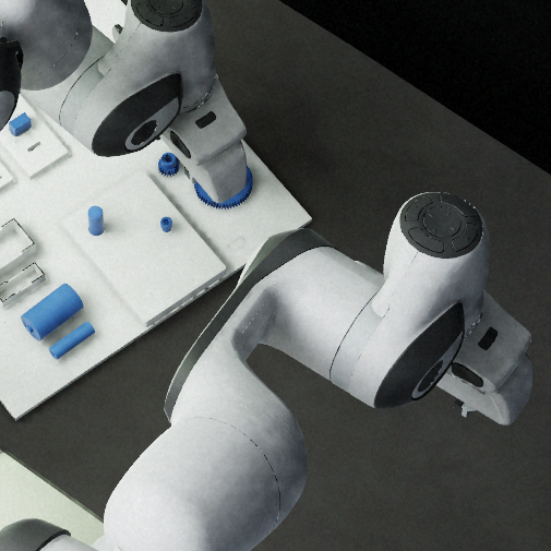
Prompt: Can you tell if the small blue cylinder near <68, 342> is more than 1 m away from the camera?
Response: yes

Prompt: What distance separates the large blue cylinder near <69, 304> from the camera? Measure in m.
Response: 2.9 m

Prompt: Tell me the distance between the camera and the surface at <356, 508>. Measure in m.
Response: 2.8 m

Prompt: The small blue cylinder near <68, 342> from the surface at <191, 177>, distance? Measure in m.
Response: 0.2 m

